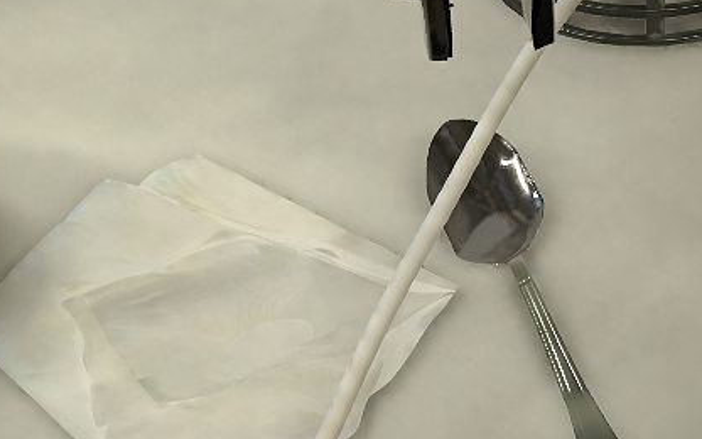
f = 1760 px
Question: In this picture, how far from the camera is the metal spoon located at [495, 198]? Measure in centimetres. Just the number.
Answer: 79.7

Question: Can you tell how far point [419, 404] is from the camera? Measure in centimetres. Just the number.
Answer: 71.4

Question: Is the wire stand located at [655, 2] nearer to the camera than point [5, 362], or the other way round?
Answer: point [5, 362]

Question: Could you tell me how far apart the metal spoon located at [495, 198] and point [652, 343] really are? Measure in centimetres. Just the number.
Answer: 10.9

Question: what depth is the white napkins located at [245, 319] at
Measure in centimetres. Just the number.
Answer: 75.2

Question: How far does point [652, 343] lie from the point of view of this shot? Measure in centimetres. Just the number.
Answer: 72.8

Question: the depth at point [226, 159]? Measure in centimetres. Just the number.
Answer: 84.3

